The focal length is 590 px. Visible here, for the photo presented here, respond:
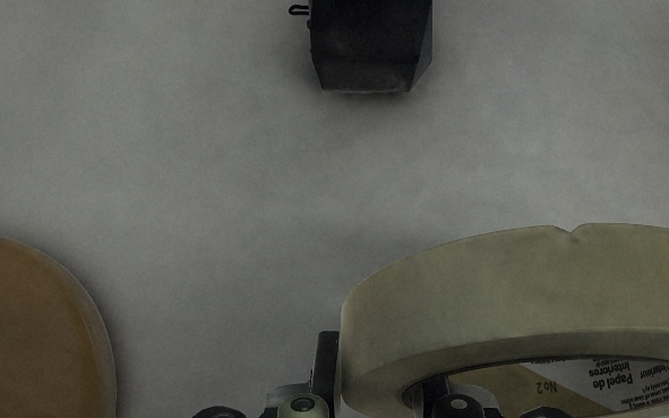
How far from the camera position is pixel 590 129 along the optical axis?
280 mm

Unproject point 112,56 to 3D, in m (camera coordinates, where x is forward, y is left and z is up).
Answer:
(0.318, 0.118, 0.082)

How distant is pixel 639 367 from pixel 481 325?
9.1 centimetres

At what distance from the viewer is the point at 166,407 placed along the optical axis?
23.8 cm

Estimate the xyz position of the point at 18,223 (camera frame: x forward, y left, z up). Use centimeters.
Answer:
(27.8, 14.4, -0.6)

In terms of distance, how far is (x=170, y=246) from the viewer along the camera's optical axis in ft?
0.878

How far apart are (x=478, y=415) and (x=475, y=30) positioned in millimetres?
231

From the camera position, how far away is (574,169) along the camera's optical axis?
0.271 meters

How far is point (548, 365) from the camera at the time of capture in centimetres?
20.5

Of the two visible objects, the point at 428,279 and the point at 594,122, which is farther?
the point at 594,122

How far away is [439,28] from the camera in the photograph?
0.313m

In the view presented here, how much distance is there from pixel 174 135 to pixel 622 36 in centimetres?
23.9

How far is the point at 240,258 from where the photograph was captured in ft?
0.862

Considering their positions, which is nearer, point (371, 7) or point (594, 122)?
point (371, 7)

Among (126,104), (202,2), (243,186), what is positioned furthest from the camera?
(202,2)

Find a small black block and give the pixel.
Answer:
(345, 20)

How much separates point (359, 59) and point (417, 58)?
0.026 meters

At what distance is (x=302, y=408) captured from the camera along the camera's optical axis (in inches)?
5.49
